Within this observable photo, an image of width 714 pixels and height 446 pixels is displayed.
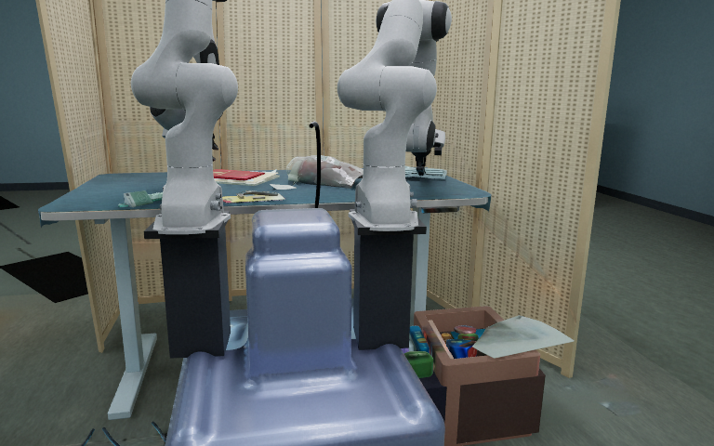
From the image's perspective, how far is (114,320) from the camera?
2369 mm

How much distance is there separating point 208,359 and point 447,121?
5.165 feet

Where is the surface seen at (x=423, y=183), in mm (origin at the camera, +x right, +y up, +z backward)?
(252, 150, -1974)

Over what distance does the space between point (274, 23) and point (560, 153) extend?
1.41 m

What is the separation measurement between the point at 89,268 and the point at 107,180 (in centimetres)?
38.1

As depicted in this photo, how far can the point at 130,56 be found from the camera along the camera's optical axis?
91.31 inches

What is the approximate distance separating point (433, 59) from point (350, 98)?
433mm

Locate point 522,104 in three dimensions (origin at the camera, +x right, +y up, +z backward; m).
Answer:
(0.638, 0.458, -2.018)

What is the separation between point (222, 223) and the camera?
4.244ft

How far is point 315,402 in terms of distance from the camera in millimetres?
1196

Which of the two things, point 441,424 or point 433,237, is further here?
point 433,237

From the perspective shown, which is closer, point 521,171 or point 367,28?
point 521,171

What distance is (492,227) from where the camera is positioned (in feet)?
7.28

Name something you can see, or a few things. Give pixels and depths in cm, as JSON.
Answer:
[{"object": "packaged razor", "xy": [243, 199], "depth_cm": 162.8}, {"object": "translucent plastic bag", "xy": [332, 177], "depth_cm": 187.1}, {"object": "red certificate book", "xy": [244, 174], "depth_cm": 200.3}]

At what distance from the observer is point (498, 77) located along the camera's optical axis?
6.851 ft

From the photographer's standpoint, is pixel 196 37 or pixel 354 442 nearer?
pixel 354 442

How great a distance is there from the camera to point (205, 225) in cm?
125.3

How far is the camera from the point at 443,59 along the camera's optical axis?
2.41 m
